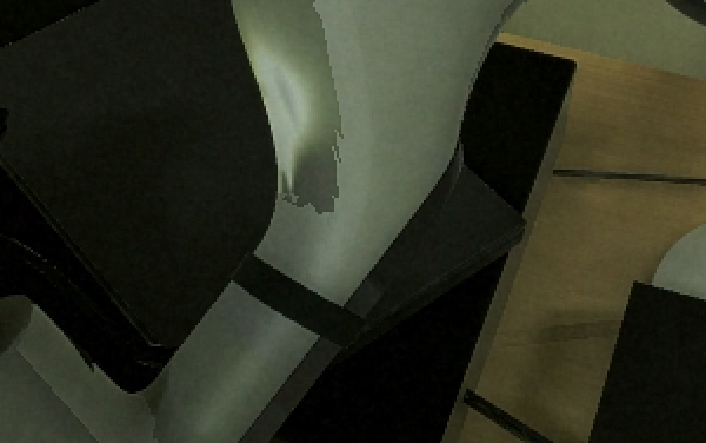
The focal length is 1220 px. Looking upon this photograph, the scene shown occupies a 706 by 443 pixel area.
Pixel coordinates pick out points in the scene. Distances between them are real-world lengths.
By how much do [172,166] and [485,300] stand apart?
218mm

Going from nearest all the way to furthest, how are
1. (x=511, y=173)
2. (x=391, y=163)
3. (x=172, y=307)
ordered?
(x=391, y=163) → (x=172, y=307) → (x=511, y=173)

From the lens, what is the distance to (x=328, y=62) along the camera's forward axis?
0.420 metres

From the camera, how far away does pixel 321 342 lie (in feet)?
1.461

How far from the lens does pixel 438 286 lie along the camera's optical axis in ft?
2.422

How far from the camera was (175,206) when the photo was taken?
76.9 centimetres

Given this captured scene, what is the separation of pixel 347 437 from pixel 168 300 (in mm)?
135

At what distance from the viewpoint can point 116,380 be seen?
716 millimetres

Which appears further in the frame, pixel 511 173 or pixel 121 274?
pixel 511 173

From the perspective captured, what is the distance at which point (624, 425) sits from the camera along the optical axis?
0.752m

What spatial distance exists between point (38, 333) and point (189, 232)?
13.47 inches

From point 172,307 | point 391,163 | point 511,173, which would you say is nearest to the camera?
point 391,163

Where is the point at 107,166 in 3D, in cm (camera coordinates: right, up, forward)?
(-15.7, 3.5, 79.1)

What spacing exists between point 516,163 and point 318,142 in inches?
15.74

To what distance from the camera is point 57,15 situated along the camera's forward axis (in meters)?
0.915

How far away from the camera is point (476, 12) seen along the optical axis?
0.428m

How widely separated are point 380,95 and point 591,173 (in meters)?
0.527

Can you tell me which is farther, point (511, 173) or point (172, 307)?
point (511, 173)

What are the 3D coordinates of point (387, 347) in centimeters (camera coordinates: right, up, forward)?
(2.0, -7.5, 72.7)

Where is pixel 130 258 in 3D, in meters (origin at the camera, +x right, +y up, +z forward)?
(-0.135, -0.022, 0.744)

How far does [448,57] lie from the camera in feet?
1.407

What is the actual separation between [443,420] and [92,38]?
375 mm

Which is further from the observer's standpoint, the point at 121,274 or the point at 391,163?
the point at 121,274
